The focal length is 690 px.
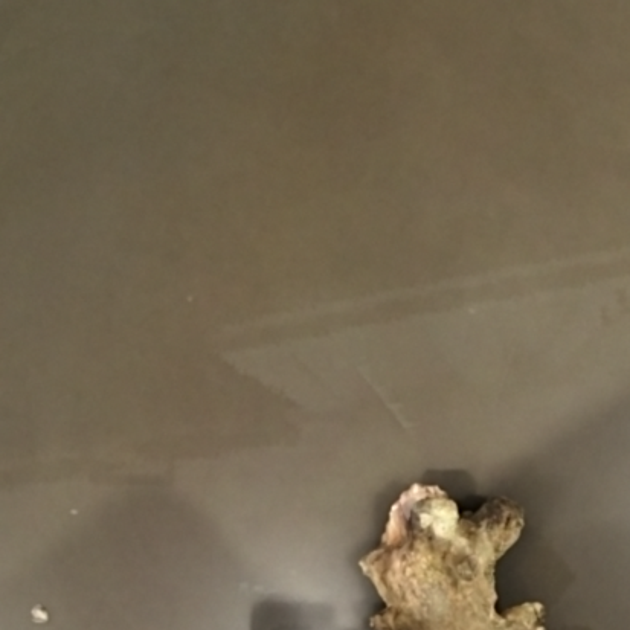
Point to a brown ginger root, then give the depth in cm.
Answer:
(443, 580), 15.2 cm

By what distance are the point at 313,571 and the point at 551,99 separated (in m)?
0.16

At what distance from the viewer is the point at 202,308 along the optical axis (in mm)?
204

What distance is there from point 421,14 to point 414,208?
7.4cm

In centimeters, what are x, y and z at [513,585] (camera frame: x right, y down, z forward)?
(5.2, 7.3, 16.9)

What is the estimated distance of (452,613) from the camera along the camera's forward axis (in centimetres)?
14.9

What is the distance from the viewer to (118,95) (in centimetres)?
23.0

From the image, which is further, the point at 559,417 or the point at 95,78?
the point at 95,78

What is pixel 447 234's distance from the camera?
19.6 cm

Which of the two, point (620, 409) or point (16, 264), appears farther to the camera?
point (16, 264)

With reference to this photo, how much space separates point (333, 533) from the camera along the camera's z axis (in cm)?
18.1

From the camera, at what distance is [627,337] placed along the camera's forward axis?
0.587 feet

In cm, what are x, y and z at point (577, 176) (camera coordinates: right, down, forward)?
(7.8, -4.3, 19.3)

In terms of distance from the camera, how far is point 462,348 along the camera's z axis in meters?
0.19

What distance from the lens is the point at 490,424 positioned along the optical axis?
0.592ft

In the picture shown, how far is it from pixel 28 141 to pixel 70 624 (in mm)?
165

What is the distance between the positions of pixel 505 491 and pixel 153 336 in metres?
0.11

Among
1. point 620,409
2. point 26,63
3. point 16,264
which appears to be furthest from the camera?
point 26,63
